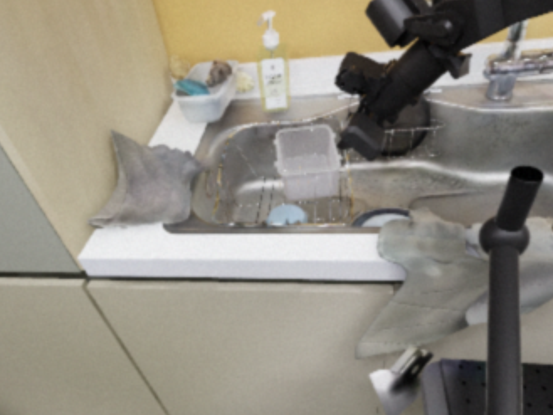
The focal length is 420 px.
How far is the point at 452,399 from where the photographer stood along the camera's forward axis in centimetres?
54.5

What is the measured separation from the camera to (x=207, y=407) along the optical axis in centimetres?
101.7

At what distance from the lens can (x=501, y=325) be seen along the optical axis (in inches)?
10.95

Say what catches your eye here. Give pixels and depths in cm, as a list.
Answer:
- clear plastic container (313, 189): 85.7 cm
- grey green cloth (456, 273): 56.6 cm
- plastic tub (202, 113): 95.6 cm
- silver faucet (506, 63): 88.1 cm
- soap dispenser bottle (271, 93): 96.0 cm

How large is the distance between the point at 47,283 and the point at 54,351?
265mm

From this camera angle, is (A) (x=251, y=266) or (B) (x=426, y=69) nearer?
(B) (x=426, y=69)

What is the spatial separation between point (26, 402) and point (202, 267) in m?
0.91

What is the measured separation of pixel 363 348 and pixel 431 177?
0.51 meters

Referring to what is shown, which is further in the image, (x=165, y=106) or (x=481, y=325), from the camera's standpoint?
(x=165, y=106)

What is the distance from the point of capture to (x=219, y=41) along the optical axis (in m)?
1.05

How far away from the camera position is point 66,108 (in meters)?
0.67

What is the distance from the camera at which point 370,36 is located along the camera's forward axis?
1.01m

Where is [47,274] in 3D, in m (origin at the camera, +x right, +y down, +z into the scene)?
(-0.433, 0.129, 0.760)

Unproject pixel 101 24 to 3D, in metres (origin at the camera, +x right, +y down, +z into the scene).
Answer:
(-0.323, -0.332, 0.783)

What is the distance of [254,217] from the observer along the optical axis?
999 millimetres

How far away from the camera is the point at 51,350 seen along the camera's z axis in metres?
0.91

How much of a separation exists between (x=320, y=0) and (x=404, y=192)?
1.565ft

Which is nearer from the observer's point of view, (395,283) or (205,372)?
(395,283)
